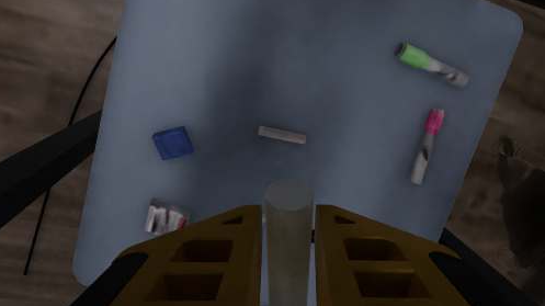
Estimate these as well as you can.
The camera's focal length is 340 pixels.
> How wide does the hand have to open to take the blue eraser block @ (x=179, y=144)? (in inches) Return JSON.
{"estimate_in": 1.3}
> Please tell me the depth of the green capped marker @ (x=461, y=78) as seen from the camera. (in inches) Return JSON.
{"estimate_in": 15.7}
> What's farther from the viewpoint: the pink capped marker @ (x=418, y=169) or the blue eraser block @ (x=179, y=144)? Return JSON.
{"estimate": "pink capped marker"}
